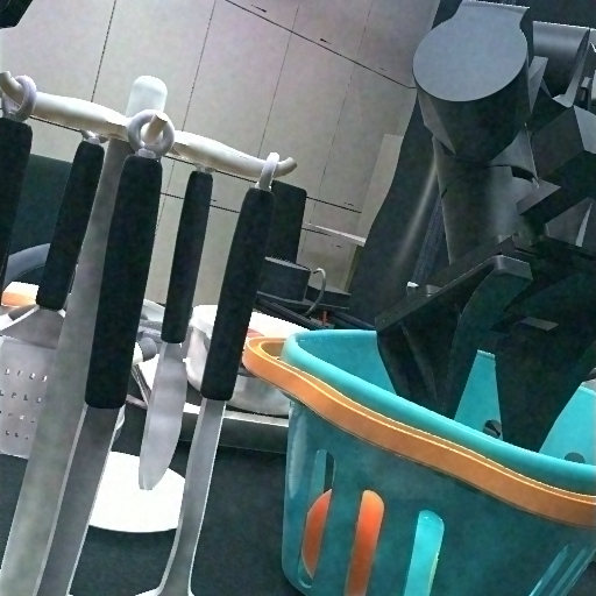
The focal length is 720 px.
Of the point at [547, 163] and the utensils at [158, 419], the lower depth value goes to the utensils at [158, 419].
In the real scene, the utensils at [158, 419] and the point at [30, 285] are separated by 56.1 cm, point to point.
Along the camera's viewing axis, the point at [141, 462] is 26.2 cm out.
